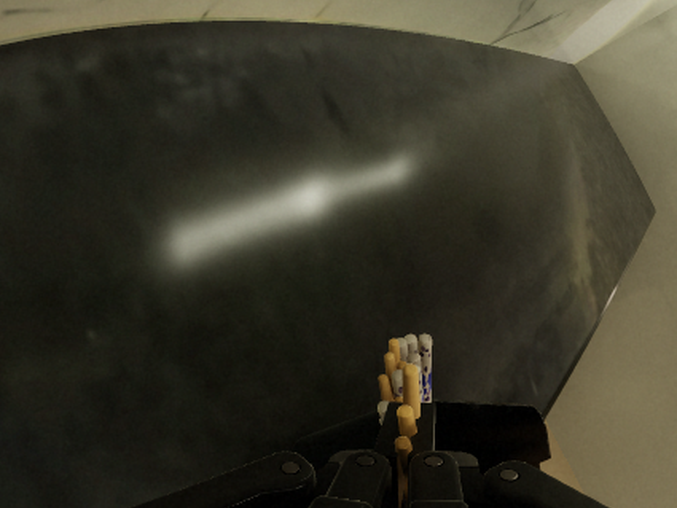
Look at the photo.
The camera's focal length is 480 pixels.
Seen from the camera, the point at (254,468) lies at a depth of 106 mm.
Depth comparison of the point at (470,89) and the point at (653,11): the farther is the point at (653,11).
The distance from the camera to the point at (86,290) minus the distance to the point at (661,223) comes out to -1057 mm.
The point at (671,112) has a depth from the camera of 1226 mm.
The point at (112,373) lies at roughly 277 mm from the camera.
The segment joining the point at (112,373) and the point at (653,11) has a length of 1576 mm.
